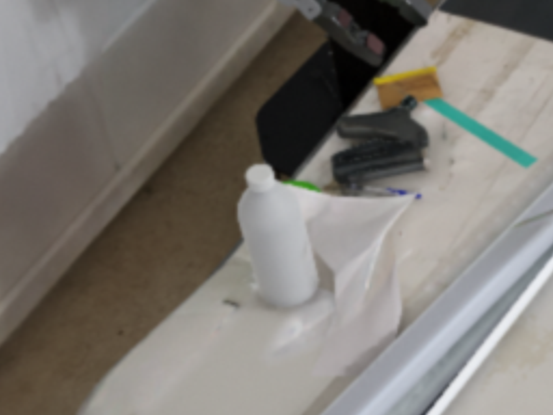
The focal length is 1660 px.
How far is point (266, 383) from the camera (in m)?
2.258
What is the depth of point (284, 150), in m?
3.585
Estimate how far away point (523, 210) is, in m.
2.417
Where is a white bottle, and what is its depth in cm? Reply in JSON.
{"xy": [277, 215], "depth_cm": 221.8}
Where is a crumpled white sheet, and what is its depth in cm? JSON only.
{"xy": [186, 409], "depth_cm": 224.4}
